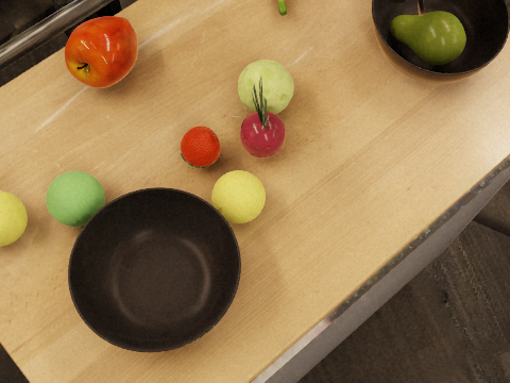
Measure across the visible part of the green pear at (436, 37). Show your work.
Actual size ≈ 8.0 cm
Edge pixels: (401, 42), (465, 34)
Size in pixels = sqrt((465 - 401)^2 + (42 - 34)^2) = 64 px
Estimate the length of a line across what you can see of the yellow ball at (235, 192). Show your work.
Actual size ≈ 5.8 cm
Edge pixels: (220, 177), (258, 215)
Size in pixels = sqrt((258 - 220)^2 + (215 - 177)^2) = 54 px
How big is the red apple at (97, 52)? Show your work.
Actual size ≈ 7.9 cm
Edge pixels: (65, 52), (137, 52)
Size in pixels = 137 - 65 = 72 px
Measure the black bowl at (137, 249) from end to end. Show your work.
Actual size ≈ 17.2 cm
Edge pixels: (68, 269), (241, 269)
Size in pixels = 241 - 68 = 173 px
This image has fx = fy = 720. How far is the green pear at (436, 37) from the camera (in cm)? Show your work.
Distance from the camera = focal length * actual size / size in pixels = 720 * 8.0 / 64 = 90.0 cm
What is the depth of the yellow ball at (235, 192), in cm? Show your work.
Distance from the camera = focal length * actual size / size in pixels = 720 * 5.8 / 54 = 77.3 cm
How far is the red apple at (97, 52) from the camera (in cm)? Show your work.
Distance from the camera = focal length * actual size / size in pixels = 720 * 7.9 / 72 = 79.0 cm
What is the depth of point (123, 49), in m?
0.82
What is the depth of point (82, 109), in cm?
85.0
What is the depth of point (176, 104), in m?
0.86
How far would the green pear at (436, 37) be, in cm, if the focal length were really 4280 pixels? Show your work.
Distance from the camera = focal length * actual size / size in pixels = 4280 * 8.0 / 64 = 535.0 cm
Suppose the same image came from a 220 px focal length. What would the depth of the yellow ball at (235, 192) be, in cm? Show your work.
Distance from the camera = focal length * actual size / size in pixels = 220 * 5.8 / 54 = 23.6 cm
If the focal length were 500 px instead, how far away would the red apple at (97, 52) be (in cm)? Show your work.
Distance from the camera = focal length * actual size / size in pixels = 500 * 7.9 / 72 = 54.9 cm
